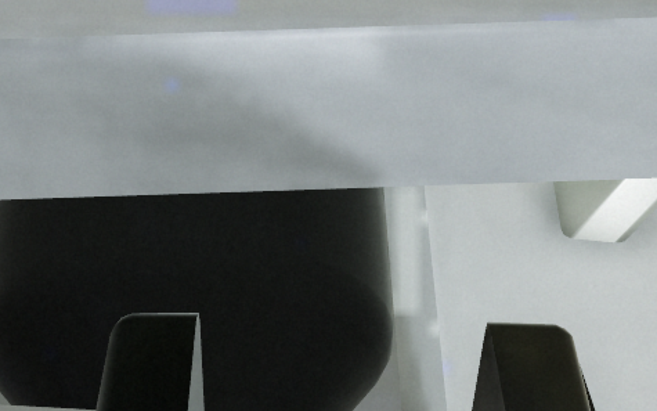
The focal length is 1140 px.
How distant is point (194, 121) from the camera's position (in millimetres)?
77

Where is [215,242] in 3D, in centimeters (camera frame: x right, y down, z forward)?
(-4.0, 1.3, 39.7)

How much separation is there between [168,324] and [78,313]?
12.39 inches

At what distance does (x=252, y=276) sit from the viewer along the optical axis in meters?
0.40

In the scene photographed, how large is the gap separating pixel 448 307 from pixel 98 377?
25.3 centimetres

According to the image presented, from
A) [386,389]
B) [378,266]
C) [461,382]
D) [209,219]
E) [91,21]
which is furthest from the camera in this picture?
[386,389]

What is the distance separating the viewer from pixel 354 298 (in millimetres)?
424

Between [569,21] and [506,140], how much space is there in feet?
0.04

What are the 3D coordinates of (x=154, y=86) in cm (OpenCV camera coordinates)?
(-1.1, -0.8, 7.4)

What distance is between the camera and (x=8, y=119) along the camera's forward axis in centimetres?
7.6

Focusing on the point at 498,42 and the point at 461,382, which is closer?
the point at 498,42

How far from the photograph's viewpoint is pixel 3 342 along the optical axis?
1.380 ft

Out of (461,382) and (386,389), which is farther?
(386,389)

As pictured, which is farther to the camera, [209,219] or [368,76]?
[209,219]

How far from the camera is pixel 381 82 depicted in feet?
0.24

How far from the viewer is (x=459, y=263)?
0.587 ft

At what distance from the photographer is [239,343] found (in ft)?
1.32

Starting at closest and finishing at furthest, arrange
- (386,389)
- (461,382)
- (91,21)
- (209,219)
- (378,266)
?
(91,21), (461,382), (209,219), (378,266), (386,389)

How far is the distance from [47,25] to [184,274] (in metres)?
0.33

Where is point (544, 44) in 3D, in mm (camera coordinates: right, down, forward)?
(13, -10, 72)

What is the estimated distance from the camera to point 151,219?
1.313 feet

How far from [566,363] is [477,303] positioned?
84mm
